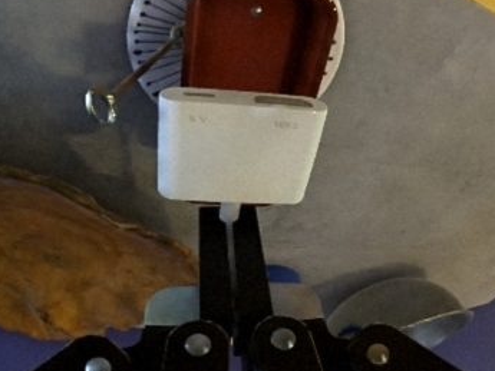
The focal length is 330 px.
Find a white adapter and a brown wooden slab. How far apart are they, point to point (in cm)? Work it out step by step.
White adapter: at (240, 139), depth ~ 7.2 cm
Brown wooden slab: at (20, 251), depth ~ 26.4 cm
Offset in the image plane ~ 20.1 cm
Depth offset = 26.4 - 7.2 = 19.2 cm
Distance = sqrt(offset in the image plane**2 + depth offset**2) = sqrt(20.1**2 + 19.2**2) = 27.8 cm
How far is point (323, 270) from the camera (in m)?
0.289
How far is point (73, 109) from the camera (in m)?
0.181
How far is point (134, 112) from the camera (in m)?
0.182
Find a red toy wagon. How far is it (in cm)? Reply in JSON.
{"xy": [257, 23], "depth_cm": 11.7}
